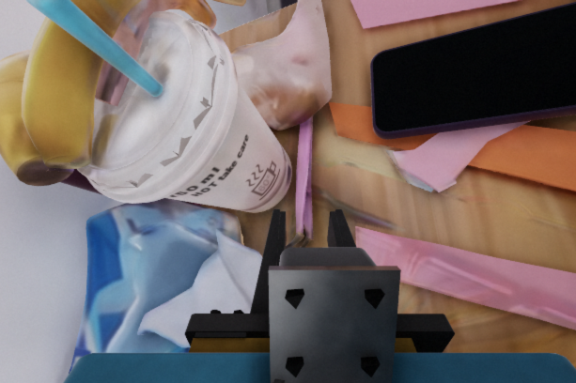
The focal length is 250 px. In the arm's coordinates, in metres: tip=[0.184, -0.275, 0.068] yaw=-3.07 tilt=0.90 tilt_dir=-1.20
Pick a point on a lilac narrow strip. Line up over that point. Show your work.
Lilac narrow strip: at (303, 178)
Where the gripper would land: (320, 232)
Gap right in the image ≈ -0.007 m
Gap up in the image ≈ 0.038 m
Image right, in the arm's axes = (cos(yaw), sin(yaw)) = (cos(-3.07), sin(-3.07)) = (-0.997, -0.072)
Image up, in the arm's axes = (-sin(yaw), cos(yaw)) = (0.072, -0.997)
Move = gap right * image right + gap up * image up = -0.007 * (-0.997, -0.072) + 0.038 * (0.072, -0.997) = (0.010, -0.037) m
New position = tip + move = (0.184, -0.275) + (0.010, -0.037) = (0.194, -0.312) m
Distance to move = sqrt(0.010^2 + (-0.037)^2) = 0.038 m
Lined up to begin with (within 0.02 m)? 0.038 >= 0.02, so no
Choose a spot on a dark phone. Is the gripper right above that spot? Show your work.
Dark phone: at (439, 86)
Where the gripper would land: (320, 232)
Gap right in the image ≈ 0.085 m
Gap up in the image ≈ 0.090 m
Image right, in the arm's axes = (cos(yaw), sin(yaw)) = (cos(-3.07), sin(-3.07)) = (-0.997, -0.072)
Image up, in the arm's axes = (-sin(yaw), cos(yaw)) = (0.072, -0.997)
Move = gap right * image right + gap up * image up = 0.085 * (-0.997, -0.072) + 0.090 * (0.072, -0.997) = (-0.078, -0.096) m
New position = tip + move = (0.184, -0.275) + (-0.078, -0.096) = (0.106, -0.371) m
Distance to move = sqrt((-0.078)^2 + (-0.096)^2) = 0.124 m
Lined up (within 0.02 m)? 0.124 >= 0.02, so no
